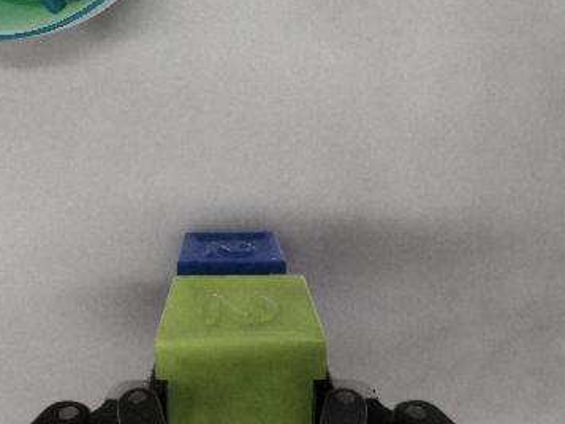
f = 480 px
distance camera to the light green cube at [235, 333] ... 6.0 in
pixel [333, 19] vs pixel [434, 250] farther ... Pixel [434, 250]
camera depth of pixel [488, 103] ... 11.1 in
